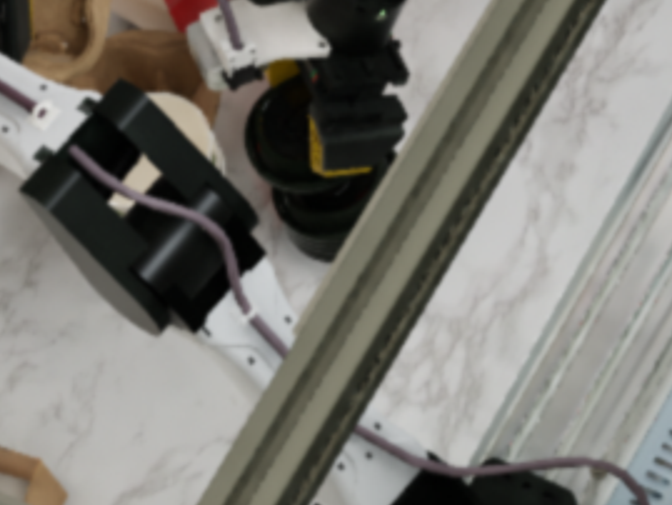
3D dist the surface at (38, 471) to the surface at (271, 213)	0.26 m
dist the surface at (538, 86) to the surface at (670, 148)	1.10 m
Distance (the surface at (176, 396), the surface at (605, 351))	0.29 m
